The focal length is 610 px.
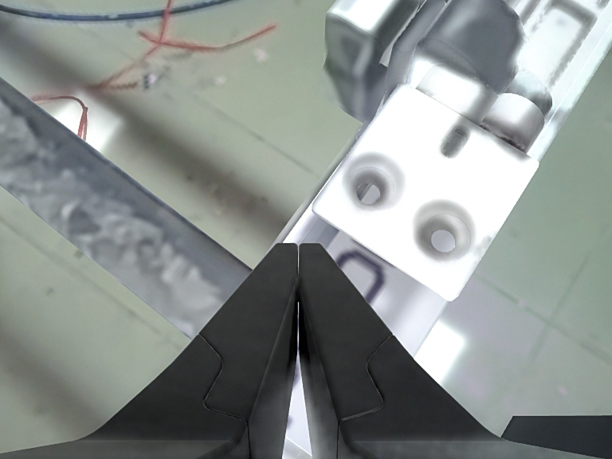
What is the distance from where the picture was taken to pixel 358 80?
19.2 cm

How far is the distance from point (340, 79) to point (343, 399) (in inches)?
5.63

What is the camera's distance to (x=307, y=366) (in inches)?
3.76

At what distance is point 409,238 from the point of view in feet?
0.466

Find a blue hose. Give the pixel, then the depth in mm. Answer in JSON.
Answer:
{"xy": [70, 18], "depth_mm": 1236}

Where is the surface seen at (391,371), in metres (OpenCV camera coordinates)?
(0.010, 0.017, 0.075)

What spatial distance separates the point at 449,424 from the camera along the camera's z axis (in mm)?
65

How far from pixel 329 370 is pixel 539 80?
5.25 inches

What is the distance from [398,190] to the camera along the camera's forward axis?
0.478 feet

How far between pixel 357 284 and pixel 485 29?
80 mm

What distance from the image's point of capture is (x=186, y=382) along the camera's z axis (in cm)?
7.2

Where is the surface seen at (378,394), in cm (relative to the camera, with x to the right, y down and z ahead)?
(0.8, 1.9, 7.0)

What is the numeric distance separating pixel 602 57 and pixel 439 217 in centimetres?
10.2

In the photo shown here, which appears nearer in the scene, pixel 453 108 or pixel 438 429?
pixel 438 429

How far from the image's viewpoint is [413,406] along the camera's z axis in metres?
0.068

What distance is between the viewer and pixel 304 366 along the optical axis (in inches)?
3.97

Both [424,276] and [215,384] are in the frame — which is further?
[424,276]

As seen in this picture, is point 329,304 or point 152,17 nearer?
point 329,304
